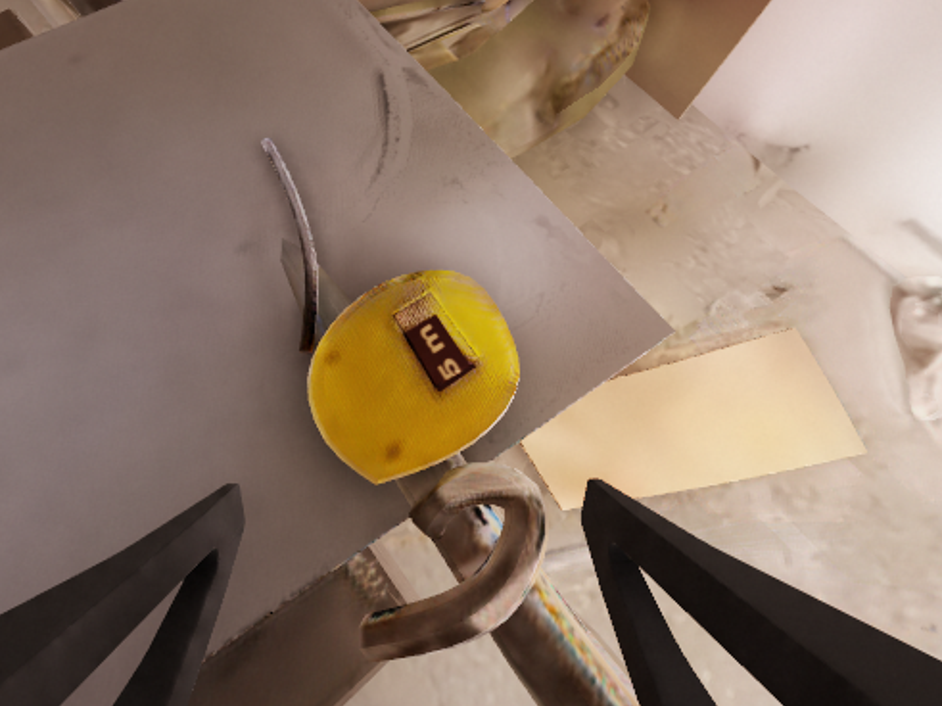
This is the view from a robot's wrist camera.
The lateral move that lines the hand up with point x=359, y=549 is 2.1 cm to the left.
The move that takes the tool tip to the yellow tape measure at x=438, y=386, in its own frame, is 0.9 cm to the right, 0.7 cm up and 4.7 cm forward.
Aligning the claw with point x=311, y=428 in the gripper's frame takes 4.3 cm to the left and 2.4 cm down.
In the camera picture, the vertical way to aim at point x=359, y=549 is down.
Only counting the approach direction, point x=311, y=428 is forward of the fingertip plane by 6.5 cm.
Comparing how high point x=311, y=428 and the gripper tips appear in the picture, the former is higher.
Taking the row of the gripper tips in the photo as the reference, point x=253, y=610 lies below it.
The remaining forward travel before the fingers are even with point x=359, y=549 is 3.8 cm.
